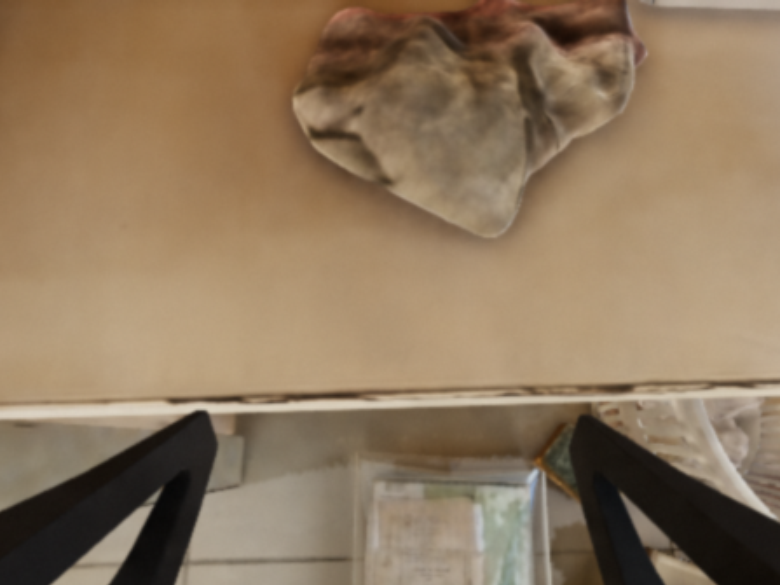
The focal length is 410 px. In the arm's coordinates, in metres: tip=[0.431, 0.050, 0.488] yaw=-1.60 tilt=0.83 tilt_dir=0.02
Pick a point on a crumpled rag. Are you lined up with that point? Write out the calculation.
Crumpled rag: at (505, 112)
Spot straight below the gripper: (417, 443)
Offset right in the image ≈ 0.044 m
Offset up in the image ≈ 0.137 m
Image right, in the arm's axes = (cos(yaw), sin(yaw)) = (cos(-1.60), sin(-1.60)) = (-0.029, -1.000)
Image up, in the arm's axes = (-sin(yaw), cos(yaw)) = (1.000, -0.029)
Move = offset right · image right + offset up · image up = 0.044 · (-0.029, -1.000) + 0.137 · (1.000, -0.029) = (0.136, -0.048) m
Target = tip + move = (0.431, 0.050) + (0.136, -0.048) = (0.567, 0.002) m
Length of the move = √(0.136² + (-0.048)²) = 0.144 m
Lined up (within 0.02 m)? 0.144 ≥ 0.02, so no
